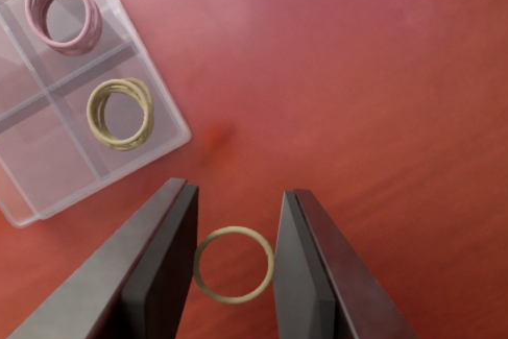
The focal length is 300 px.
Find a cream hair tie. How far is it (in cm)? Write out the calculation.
Position in the image: (257, 291)
Endpoints: (194, 265), (275, 265)
Apparent span = 275 - 194 = 81 px
Physical span: about 2.0 cm
Depth = focal length * physical span / apparent span = 300 * 2.0 / 81 = 7.4 cm
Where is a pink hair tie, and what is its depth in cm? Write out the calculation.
Position in the image: (73, 44)
Endpoints: (25, 11), (91, 11)
Apparent span = 91 - 25 = 66 px
Physical span: about 2.0 cm
Depth = focal length * physical span / apparent span = 300 * 2.0 / 66 = 9.1 cm
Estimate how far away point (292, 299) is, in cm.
5.1
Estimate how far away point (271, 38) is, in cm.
10.3
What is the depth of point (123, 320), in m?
0.036
